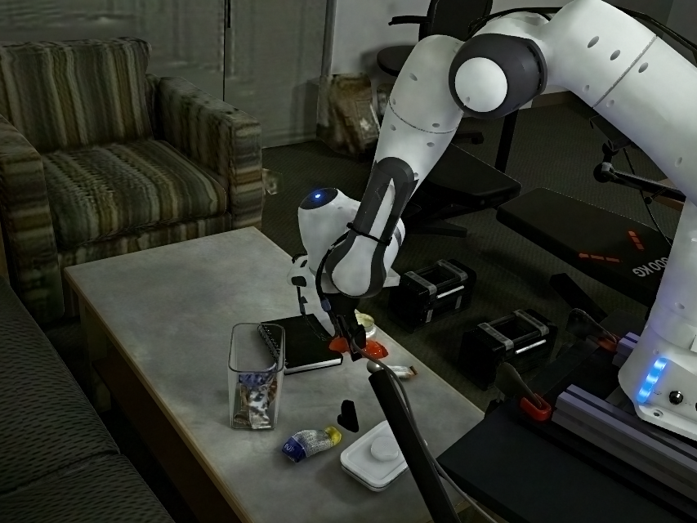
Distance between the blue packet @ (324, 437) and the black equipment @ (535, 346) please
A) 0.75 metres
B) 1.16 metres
B) 1.16 metres
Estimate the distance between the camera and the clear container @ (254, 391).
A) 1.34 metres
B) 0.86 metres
A) 1.34 metres
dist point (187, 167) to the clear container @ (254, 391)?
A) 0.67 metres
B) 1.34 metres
B) 1.34 metres
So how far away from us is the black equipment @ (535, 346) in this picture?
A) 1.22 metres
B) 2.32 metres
B) 2.32 metres
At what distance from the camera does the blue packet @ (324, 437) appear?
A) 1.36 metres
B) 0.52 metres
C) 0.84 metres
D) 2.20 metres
A) 1.36 metres
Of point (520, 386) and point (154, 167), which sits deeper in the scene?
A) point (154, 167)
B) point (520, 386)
A) point (154, 167)
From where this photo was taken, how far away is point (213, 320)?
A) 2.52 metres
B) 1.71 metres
B) 1.71 metres
